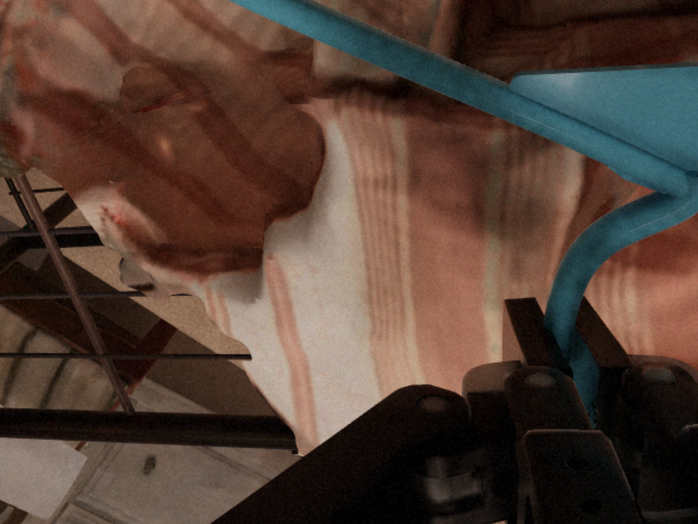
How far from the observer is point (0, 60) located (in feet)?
0.713

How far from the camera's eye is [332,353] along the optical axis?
260mm

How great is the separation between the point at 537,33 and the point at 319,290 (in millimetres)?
101

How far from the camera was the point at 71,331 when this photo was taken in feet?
4.593

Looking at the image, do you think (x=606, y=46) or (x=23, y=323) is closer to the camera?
(x=606, y=46)

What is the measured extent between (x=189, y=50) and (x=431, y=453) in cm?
16.3

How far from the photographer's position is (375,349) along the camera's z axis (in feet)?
0.806

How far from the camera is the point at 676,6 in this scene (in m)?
0.182

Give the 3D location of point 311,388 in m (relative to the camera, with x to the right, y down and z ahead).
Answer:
(-0.013, 0.046, 0.280)

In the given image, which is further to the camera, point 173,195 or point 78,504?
point 78,504

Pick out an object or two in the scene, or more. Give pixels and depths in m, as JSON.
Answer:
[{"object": "dark wire rack", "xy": [165, 423], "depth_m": 0.336}]

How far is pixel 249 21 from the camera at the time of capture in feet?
0.737

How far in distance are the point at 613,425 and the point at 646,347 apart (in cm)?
10.5

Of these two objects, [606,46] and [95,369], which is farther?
[95,369]

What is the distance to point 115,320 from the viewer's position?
1.979m

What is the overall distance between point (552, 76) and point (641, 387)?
2.06 inches

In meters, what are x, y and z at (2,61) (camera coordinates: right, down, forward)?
(-0.095, -0.055, 0.217)

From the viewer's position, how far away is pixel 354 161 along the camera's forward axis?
20.6 centimetres
